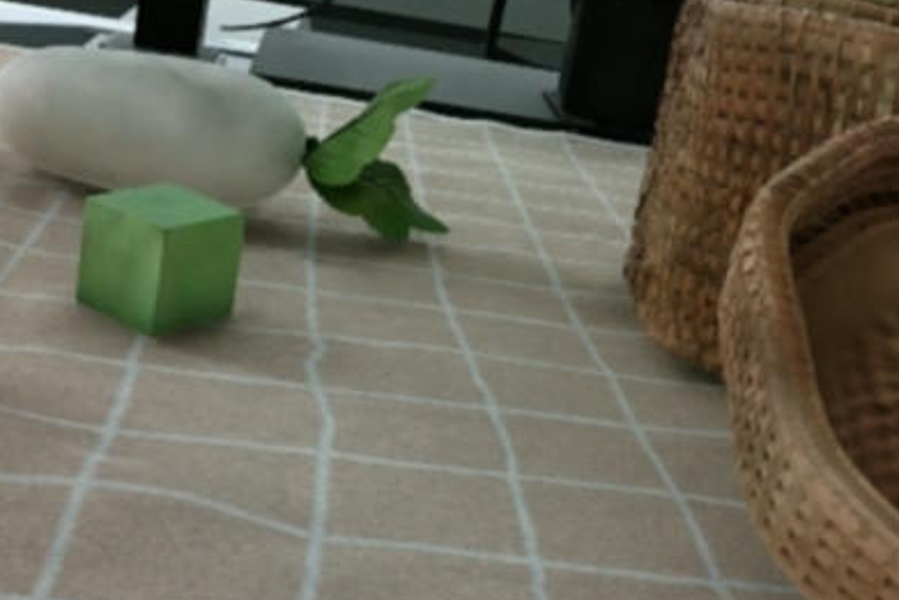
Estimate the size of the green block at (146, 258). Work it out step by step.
True size ≈ 4.7 cm
Endpoints: (80, 252), (238, 268)
Size in the image = √((238 − 80)² + (268 − 252)²) = 159 px
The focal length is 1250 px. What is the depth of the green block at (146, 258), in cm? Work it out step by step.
Depth = focal length × true size ÷ size in the image = 1250 × 4.7 ÷ 159 = 36.9 cm
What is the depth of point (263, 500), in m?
0.287
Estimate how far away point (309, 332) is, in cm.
39.3
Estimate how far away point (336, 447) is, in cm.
32.0
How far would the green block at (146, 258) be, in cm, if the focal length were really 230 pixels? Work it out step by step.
Depth = focal length × true size ÷ size in the image = 230 × 4.7 ÷ 159 = 6.8 cm
